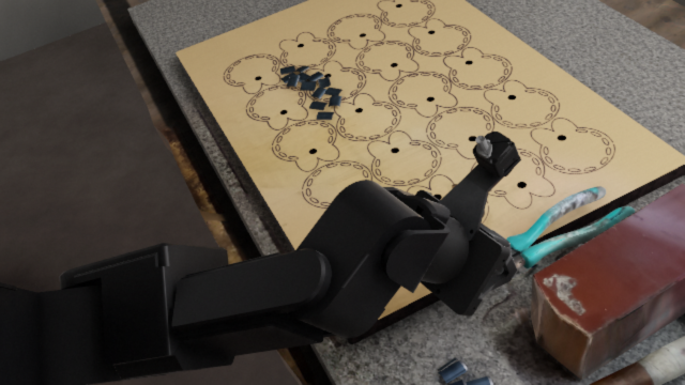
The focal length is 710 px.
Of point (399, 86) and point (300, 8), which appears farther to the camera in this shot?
point (300, 8)

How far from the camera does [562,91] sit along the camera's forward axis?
86.6cm

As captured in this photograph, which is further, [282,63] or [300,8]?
[300,8]

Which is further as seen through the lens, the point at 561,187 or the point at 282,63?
the point at 282,63

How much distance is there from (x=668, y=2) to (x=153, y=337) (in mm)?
884

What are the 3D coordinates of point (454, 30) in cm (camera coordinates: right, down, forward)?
(15.7, -22.8, 100.0)

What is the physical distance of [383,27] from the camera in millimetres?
1035

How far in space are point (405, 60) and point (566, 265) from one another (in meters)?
0.437

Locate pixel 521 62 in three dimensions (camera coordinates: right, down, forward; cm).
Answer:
(23.2, -16.8, 92.1)

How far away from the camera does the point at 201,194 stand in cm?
91.1

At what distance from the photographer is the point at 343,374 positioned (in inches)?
25.82

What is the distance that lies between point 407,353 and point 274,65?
50.5cm

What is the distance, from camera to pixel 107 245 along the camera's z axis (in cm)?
225.2

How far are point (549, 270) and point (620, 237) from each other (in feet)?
0.240

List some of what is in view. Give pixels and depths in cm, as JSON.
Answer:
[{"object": "teal handled pliers", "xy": [518, 243], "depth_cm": 66.3}, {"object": "red brown block", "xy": [593, 313], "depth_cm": 58.3}]

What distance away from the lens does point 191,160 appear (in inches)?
37.88

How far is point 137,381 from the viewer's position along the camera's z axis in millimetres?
1867

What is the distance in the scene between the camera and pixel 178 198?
2.358 meters
